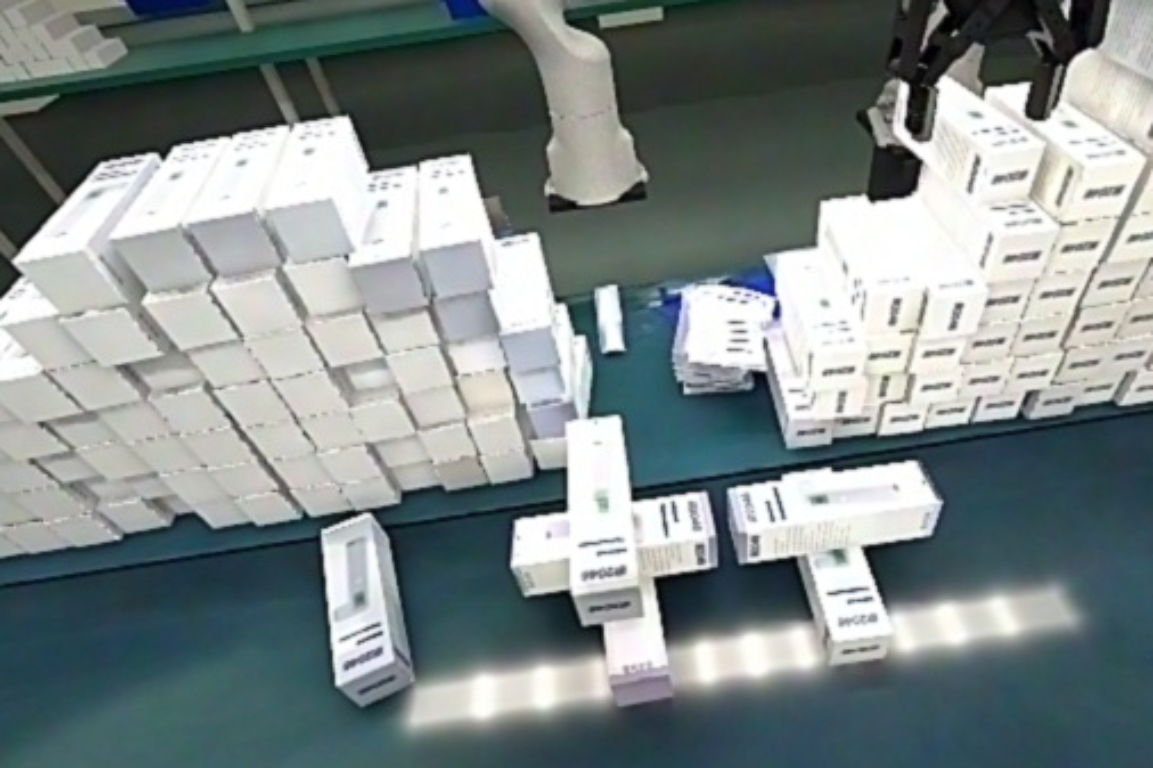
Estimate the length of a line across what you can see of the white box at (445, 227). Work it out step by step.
Physical span ≈ 5.4 cm
Edges: (419, 231), (484, 222)
Apparent span = √((484 − 419)² + (231 − 222)²) = 66 px
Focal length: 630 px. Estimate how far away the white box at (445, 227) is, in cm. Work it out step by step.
Depth = focal length × physical span ÷ apparent span = 630 × 5.4 ÷ 66 = 51.5 cm
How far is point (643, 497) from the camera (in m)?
0.674
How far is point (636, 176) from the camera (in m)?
1.123
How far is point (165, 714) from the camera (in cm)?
56.2
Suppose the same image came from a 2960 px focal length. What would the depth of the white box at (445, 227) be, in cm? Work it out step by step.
Depth = focal length × physical span ÷ apparent span = 2960 × 5.4 ÷ 66 = 242.2 cm
